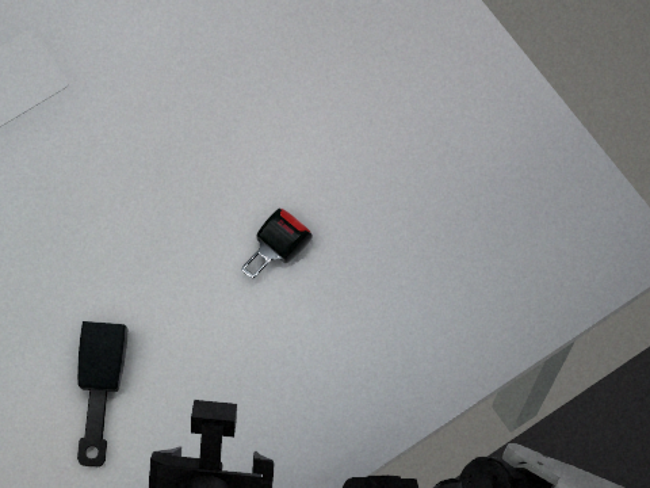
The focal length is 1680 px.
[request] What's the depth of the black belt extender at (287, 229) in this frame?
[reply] 189 cm, roughly.
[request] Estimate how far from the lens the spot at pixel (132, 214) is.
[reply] It's about 192 cm away.
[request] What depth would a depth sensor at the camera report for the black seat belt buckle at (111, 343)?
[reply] The depth is 183 cm.
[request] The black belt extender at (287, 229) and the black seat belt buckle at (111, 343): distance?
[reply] Just about 23 cm.
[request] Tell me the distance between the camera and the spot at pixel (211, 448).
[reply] Somewhere near 161 cm.
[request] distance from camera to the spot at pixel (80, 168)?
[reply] The spot at pixel (80, 168) sits about 194 cm away.
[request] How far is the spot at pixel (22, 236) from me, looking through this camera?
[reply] That's 191 cm.
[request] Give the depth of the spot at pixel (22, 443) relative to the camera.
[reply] The camera is 183 cm from the spot at pixel (22, 443).
